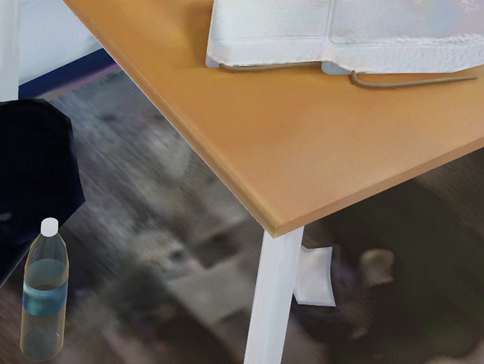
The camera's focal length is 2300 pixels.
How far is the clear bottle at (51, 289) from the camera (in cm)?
449.5
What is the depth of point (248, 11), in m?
4.03
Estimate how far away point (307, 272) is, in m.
4.74
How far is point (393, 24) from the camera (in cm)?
402.0
